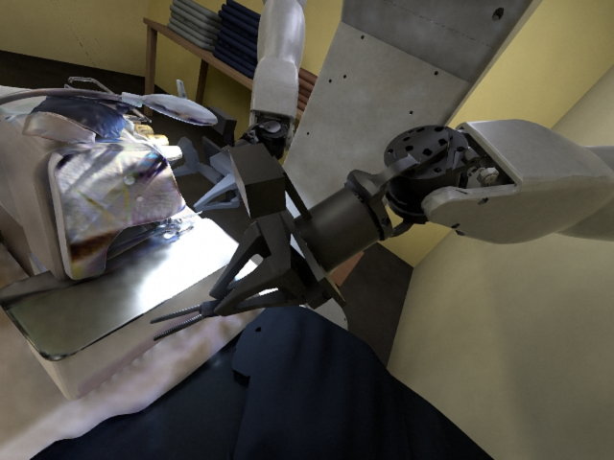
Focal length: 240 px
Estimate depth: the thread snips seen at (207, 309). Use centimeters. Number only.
21.1
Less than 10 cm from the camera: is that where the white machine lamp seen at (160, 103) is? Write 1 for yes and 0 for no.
0
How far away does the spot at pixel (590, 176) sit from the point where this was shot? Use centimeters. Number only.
18.0
